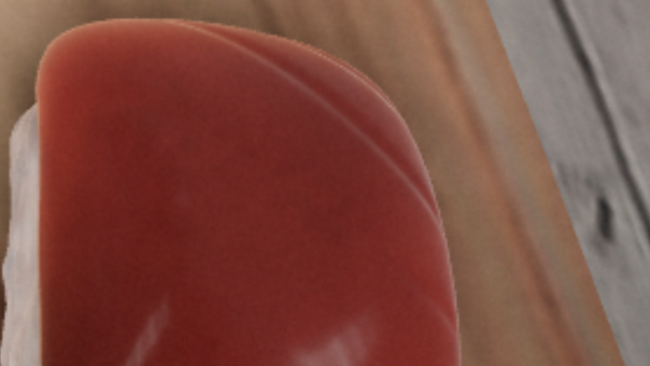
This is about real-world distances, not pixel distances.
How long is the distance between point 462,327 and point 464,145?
1.7cm

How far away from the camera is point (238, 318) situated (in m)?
0.075

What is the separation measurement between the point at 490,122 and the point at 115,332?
0.057 m

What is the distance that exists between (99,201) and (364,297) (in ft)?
0.059

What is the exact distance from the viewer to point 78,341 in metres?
0.074

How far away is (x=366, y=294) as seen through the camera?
0.080 metres

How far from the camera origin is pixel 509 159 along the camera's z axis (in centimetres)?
12.1

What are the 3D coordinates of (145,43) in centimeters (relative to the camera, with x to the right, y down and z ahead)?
(-1.2, -1.0, 8.6)

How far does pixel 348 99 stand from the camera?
0.089 meters

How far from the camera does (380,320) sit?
8.0 cm

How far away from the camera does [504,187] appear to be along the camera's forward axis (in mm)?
121

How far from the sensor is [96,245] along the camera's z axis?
0.250 ft

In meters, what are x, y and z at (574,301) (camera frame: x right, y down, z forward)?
(0.024, 0.012, 0.122)

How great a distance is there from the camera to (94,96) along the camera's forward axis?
82 mm

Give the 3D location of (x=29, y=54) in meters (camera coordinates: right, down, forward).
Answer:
(-0.024, -0.011, 0.102)
